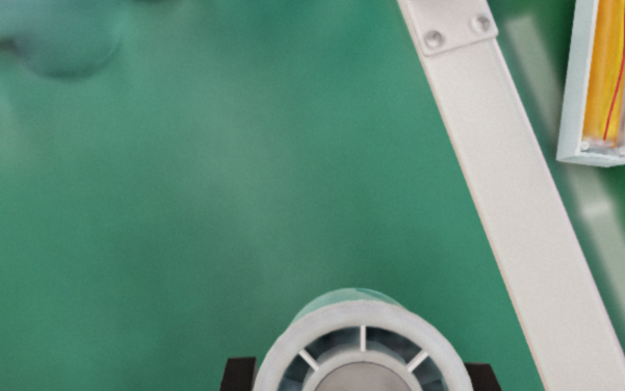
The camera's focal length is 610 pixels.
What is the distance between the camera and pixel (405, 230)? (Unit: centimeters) Around 29.5 centimeters
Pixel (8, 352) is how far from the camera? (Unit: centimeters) Around 28.6 centimeters
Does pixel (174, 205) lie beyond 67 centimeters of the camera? No
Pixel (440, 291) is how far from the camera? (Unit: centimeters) Around 29.0 centimeters
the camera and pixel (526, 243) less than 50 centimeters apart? Yes
